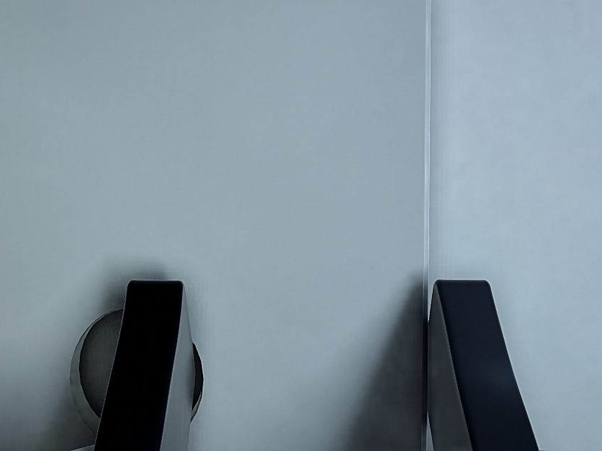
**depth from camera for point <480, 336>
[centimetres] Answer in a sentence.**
From the lens, point <480, 336> is about 10.1 cm away.

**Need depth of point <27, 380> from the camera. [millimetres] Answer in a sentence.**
The z-distance from the camera to point <27, 380> is 121 mm.

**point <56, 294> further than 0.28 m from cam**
No

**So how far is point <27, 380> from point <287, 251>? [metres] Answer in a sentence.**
The direct distance between point <27, 380> and point <287, 251> works out to 0.043 m.

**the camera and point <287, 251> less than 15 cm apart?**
Yes

